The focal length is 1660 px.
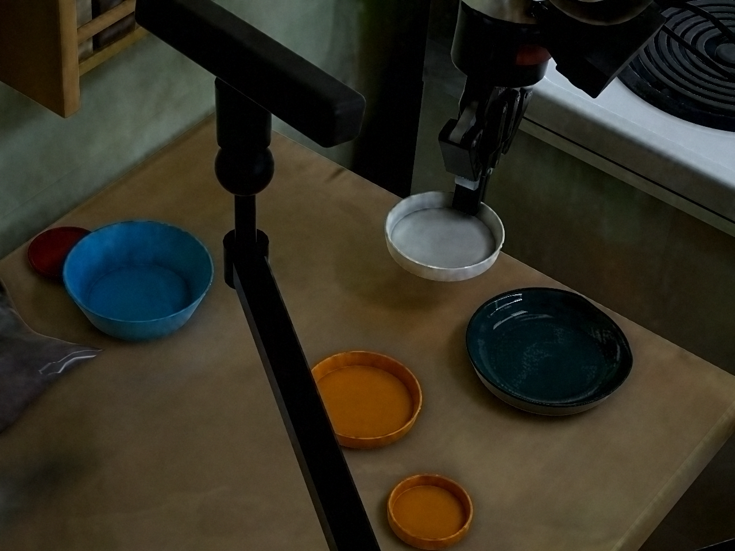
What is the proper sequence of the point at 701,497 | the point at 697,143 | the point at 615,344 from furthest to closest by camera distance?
1. the point at 701,497
2. the point at 697,143
3. the point at 615,344

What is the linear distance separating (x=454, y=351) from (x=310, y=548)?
0.223 metres

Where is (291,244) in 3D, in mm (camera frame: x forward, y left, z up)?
(1364, 62, 26)

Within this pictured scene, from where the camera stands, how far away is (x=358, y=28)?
5.412 feet

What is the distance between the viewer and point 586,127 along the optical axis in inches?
60.09

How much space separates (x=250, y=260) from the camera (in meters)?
1.063

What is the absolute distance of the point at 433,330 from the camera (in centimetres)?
130.1

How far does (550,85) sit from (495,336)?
1.137ft

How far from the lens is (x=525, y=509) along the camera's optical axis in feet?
3.857

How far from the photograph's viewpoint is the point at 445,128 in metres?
1.243

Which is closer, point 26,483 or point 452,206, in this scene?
point 26,483

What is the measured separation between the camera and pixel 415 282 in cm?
134.0

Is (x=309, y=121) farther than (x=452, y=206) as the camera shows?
No

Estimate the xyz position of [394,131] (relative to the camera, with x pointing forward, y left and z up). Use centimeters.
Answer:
(182.6, -3.0, 15.8)

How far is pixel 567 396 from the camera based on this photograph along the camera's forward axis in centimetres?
125.1

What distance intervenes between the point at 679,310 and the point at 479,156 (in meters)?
0.367

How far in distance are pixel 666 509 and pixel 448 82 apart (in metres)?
0.539
